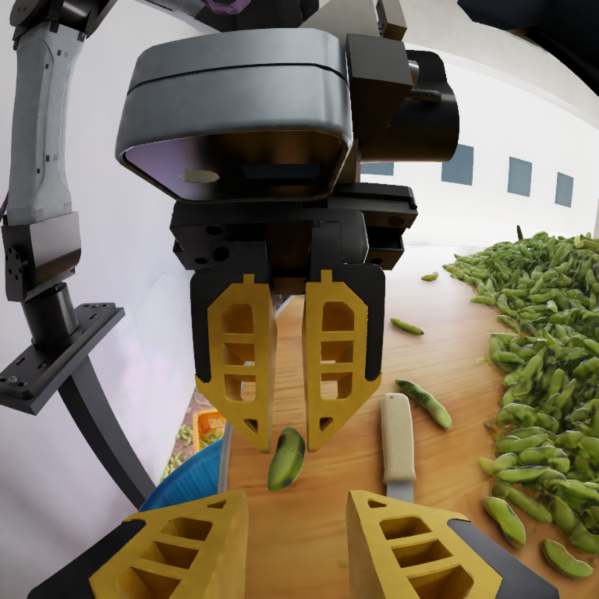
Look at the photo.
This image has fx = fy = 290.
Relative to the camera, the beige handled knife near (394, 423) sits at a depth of 7 inches.
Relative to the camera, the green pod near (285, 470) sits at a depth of 3 inches.
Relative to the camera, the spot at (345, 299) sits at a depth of 4 inches.
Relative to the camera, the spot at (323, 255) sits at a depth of 4 inches.
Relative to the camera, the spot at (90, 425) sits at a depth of 11 inches.
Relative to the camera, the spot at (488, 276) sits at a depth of 17 inches.
